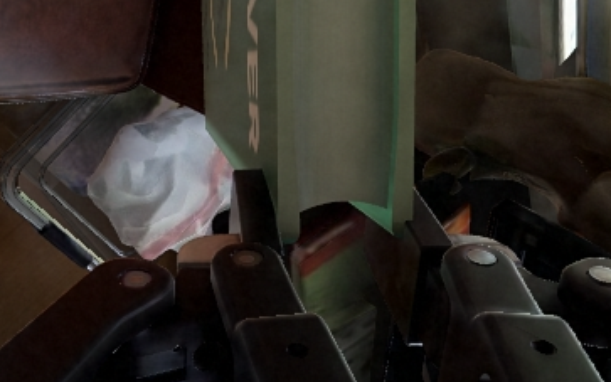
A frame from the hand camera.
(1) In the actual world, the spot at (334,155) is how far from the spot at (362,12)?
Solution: My estimate is 2.8cm.
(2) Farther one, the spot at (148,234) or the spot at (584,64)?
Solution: It's the spot at (584,64).
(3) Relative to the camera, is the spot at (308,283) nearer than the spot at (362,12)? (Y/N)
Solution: N.
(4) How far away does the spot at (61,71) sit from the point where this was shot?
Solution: That's 69.3cm.
